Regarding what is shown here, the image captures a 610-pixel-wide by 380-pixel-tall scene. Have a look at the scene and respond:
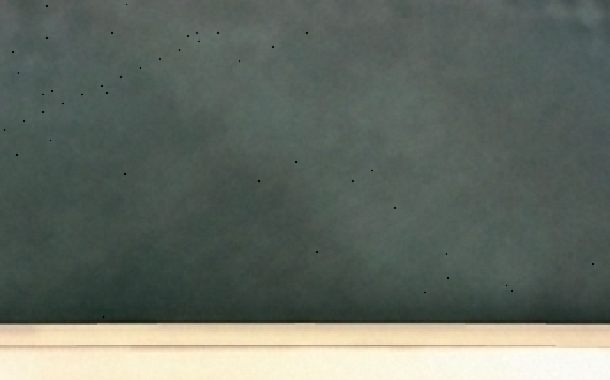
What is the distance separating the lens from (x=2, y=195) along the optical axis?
0.24m

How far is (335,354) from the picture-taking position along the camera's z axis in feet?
0.68

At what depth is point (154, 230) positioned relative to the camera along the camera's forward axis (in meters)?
0.24

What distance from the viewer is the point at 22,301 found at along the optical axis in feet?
0.80

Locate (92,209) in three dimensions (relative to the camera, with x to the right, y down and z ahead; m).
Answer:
(-0.035, 0.003, 0.244)

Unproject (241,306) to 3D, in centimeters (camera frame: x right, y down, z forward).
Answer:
(-1.1, 1.9, 24.4)

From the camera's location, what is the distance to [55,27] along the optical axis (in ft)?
0.80

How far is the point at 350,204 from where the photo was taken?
24.4 cm

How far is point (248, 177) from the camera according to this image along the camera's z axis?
0.800 ft

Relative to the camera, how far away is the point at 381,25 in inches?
9.59

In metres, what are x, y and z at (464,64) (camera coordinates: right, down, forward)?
(0.026, -0.021, 0.244)

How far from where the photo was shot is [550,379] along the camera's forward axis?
0.21 metres
